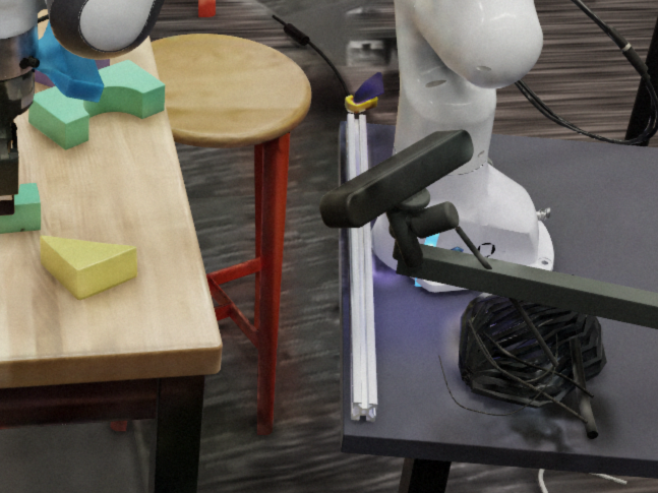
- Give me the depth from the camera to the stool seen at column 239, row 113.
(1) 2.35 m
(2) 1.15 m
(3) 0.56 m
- (1) 2.35 m
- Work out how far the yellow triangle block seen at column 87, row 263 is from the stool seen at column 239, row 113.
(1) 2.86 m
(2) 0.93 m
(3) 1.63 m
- (2) 0.93 m
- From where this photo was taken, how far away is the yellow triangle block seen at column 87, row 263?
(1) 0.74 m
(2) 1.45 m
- (2) 1.45 m
